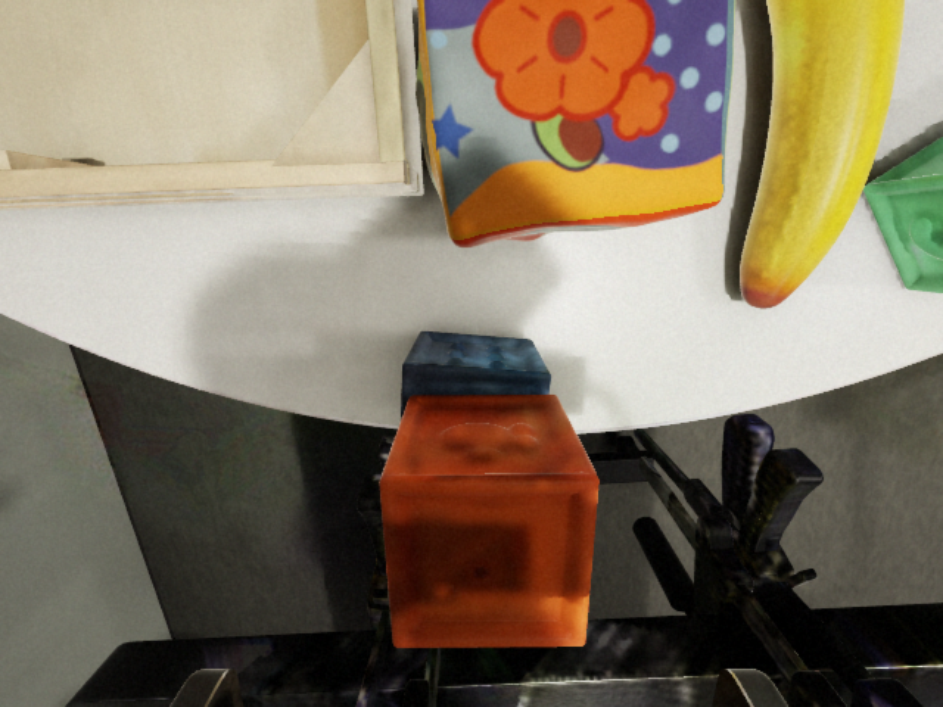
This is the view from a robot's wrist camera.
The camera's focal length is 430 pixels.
Only counting the approach direction, the blue block near column 454, row 370 is forward of the fingertip plane by 8 centimetres.
Only counting the approach direction, the spot at column 133, row 290 is forward of the fingertip plane by 13 centimetres.
Only counting the approach direction, the spot at column 753, row 61 is forward of the fingertip plane by 13 centimetres.
Only counting the approach direction, the yellow banana near column 806, row 181 is forward of the fingertip plane by 10 centimetres.
Only counting the approach direction, the spot at column 96, row 290 is forward of the fingertip plane by 13 centimetres.
Judging by eye, the orange block near column 522, row 525 is 11 centimetres from the camera.
